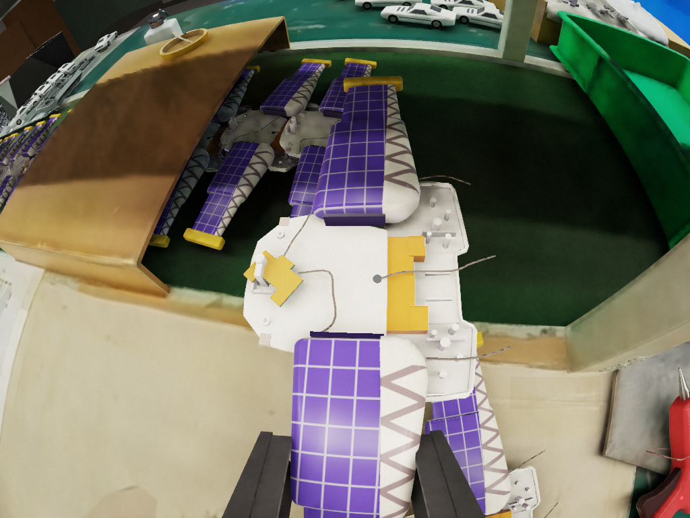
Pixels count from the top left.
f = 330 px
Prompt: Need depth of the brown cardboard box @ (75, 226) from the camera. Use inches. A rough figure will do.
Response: approximately 10 inches

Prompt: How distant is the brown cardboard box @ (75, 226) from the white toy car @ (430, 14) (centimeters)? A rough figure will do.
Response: approximately 59 centimeters

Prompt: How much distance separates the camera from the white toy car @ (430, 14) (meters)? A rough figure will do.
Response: approximately 0.44 meters

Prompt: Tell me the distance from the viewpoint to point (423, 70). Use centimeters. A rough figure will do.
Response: approximately 41 centimeters

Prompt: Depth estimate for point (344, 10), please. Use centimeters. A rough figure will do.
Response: approximately 53 centimeters

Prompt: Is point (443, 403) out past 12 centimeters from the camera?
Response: yes

